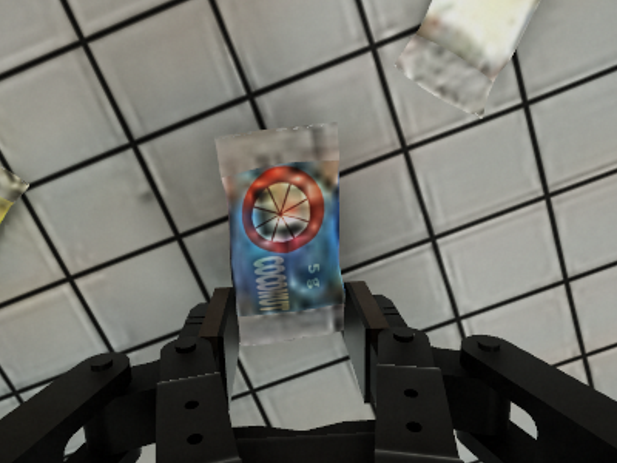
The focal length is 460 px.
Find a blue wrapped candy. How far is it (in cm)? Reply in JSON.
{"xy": [301, 198], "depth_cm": 14.1}
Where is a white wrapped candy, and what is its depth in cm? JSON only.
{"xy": [477, 16], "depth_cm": 15.5}
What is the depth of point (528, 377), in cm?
9.4
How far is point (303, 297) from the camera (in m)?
0.15
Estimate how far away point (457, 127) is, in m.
0.17
